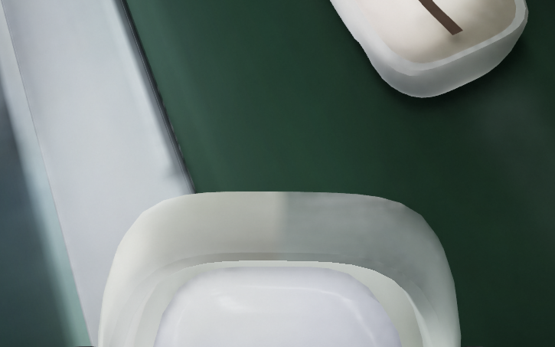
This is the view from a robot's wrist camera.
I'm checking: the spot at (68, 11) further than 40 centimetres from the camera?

No

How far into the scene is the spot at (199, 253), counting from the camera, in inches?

Around 2.6 inches

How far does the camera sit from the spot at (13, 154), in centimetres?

Around 19.9 centimetres

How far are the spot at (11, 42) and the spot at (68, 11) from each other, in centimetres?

Around 2.1 centimetres

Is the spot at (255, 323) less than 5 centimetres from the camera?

No

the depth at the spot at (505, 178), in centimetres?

Around 18.1 centimetres

